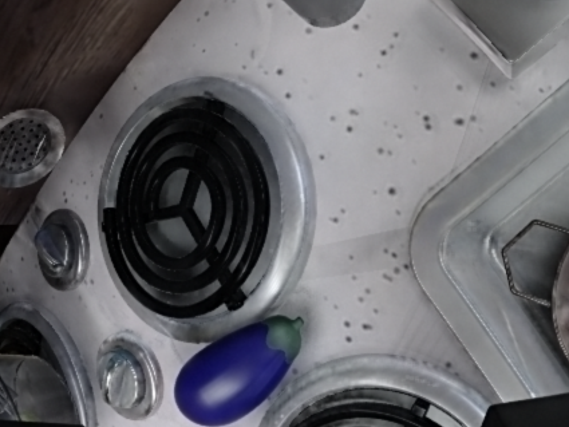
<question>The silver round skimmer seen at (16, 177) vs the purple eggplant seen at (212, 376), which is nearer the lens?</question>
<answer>the purple eggplant</answer>
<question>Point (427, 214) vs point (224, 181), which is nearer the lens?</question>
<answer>point (427, 214)</answer>
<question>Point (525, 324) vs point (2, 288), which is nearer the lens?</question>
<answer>point (525, 324)</answer>
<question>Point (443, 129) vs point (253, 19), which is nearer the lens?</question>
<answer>point (443, 129)</answer>
